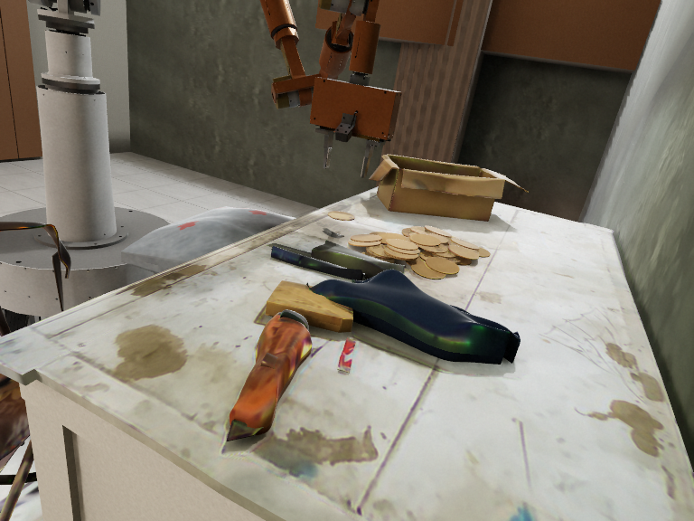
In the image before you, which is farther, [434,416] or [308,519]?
[434,416]

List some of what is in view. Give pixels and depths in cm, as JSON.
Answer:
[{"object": "chair", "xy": [61, 251], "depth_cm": 76.5}, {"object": "open cardboard box", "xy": [454, 198], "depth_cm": 102.8}, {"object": "navy blue cloth", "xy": [401, 314], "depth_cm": 51.3}, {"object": "wooden block", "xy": [313, 307], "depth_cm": 52.4}]

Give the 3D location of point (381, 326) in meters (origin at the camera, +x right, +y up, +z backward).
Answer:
(0.041, -0.077, -0.527)

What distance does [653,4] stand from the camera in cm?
195.6

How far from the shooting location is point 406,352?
50.0 centimetres

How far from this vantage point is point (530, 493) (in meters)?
0.346

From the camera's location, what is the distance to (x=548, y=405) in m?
0.451

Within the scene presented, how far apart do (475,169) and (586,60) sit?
56.54 inches

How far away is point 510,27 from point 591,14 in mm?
354

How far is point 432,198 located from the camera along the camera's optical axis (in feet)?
3.348

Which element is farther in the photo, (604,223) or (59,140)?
(604,223)

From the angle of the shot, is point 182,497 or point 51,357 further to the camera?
point 51,357

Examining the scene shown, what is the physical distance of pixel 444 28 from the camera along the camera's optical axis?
92.68 inches

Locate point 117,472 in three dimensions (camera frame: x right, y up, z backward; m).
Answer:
(-0.210, -0.193, -0.410)

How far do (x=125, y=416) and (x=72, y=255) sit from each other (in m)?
1.074

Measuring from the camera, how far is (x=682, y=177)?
0.783 metres

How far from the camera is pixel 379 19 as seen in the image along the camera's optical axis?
8.155ft

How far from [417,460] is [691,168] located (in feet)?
2.361
